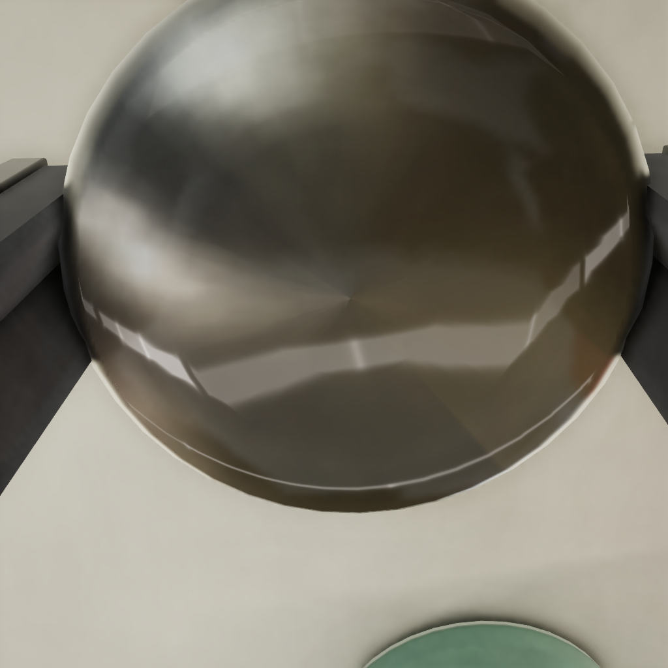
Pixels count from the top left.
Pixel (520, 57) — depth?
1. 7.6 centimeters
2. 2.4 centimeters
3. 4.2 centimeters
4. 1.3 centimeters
1
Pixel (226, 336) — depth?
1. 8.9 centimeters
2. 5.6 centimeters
1
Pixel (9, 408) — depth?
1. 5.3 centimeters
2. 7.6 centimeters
2
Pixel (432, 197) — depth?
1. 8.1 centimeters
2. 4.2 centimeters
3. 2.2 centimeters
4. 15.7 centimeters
1
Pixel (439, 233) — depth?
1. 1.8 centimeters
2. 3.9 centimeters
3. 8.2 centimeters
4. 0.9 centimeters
3
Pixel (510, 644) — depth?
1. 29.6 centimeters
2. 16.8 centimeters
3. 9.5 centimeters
2
